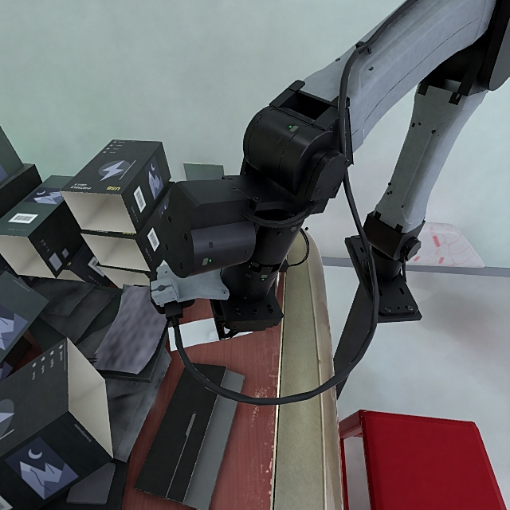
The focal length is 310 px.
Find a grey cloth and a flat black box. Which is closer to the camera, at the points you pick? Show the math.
Grey cloth: pixel (143, 327), depth ≈ 47.5 cm
Flat black box: pixel (174, 457), depth ≈ 39.3 cm
Comparison: 39.3 < 47.5
Closer: flat black box
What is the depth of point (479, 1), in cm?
25.1
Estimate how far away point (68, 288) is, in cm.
54.6
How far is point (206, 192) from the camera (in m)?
0.225
